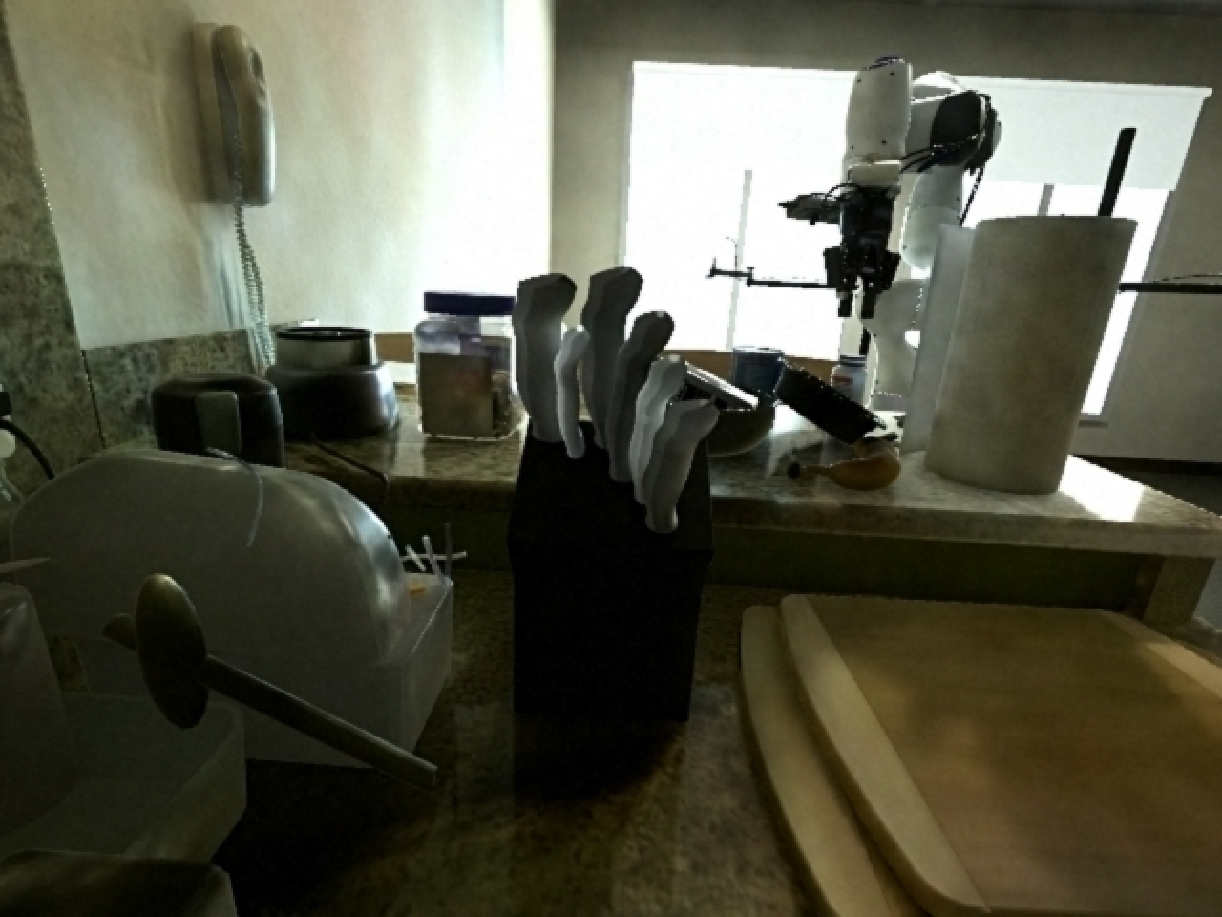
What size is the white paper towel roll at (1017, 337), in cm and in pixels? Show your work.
Physical size ≈ 28.0 cm
Opposite edges: (990, 490), (1040, 216)
Size in pixels = √((1040 - 990)² + (490 - 216)²) = 279 px
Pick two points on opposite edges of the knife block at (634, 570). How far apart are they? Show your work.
Physical size ≈ 12.9 cm
Opposite edges: (511, 563), (706, 575)
Size in pixels = √((706 - 511)² + (575 - 563)²) = 195 px
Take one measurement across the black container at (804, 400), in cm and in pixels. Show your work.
Physical size ≈ 12.1 cm
Opposite edges: (780, 377), (866, 434)
Size in pixels = √((866 - 780)² + (434 - 377)²) = 103 px
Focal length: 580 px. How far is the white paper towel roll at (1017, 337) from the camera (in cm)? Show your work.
Distance = focal length × physical size / size in pixels = 580 × 28.0 / 279 = 58.2 cm
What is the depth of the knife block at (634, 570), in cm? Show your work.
Distance = focal length × physical size / size in pixels = 580 × 12.9 / 195 = 38.4 cm
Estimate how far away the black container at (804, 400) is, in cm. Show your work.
Distance = focal length × physical size / size in pixels = 580 × 12.1 / 103 = 68.1 cm
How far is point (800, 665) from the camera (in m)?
0.455
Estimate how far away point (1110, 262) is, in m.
0.558
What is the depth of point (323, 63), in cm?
102.8
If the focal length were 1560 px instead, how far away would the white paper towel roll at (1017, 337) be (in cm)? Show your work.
Distance = focal length × physical size / size in pixels = 1560 × 28.0 / 279 = 156.6 cm
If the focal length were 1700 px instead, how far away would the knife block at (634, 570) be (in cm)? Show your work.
Distance = focal length × physical size / size in pixels = 1700 × 12.9 / 195 = 112.5 cm
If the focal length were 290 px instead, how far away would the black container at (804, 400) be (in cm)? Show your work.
Distance = focal length × physical size / size in pixels = 290 × 12.1 / 103 = 34.1 cm
